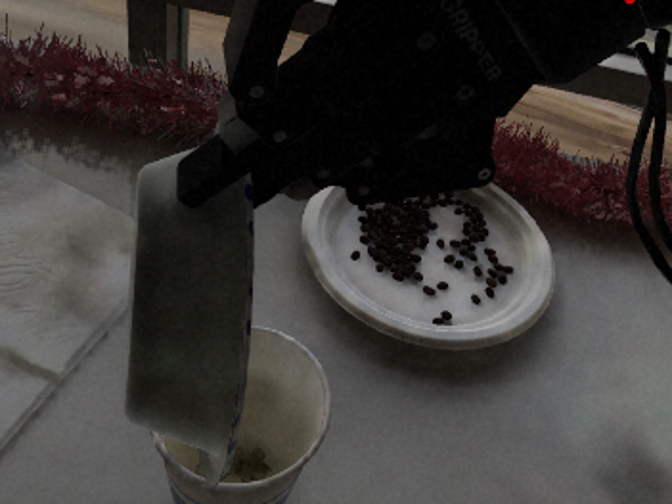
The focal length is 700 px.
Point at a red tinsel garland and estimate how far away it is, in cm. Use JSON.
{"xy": [56, 73], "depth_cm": 60.8}
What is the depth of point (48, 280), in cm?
50.0
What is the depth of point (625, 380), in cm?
56.1
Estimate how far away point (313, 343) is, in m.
0.516
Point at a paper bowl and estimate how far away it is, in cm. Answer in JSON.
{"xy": [209, 376], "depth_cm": 23.4}
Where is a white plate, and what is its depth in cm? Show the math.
Pixel: (510, 244)
Edges: (312, 270), (554, 264)
Size in the image = √((554 - 312)² + (270 - 264)²) = 242 px
True size ≈ 21.1 cm
Distance = focal length × true size / size in the image = 700 × 21.1 / 242 = 61.0 cm
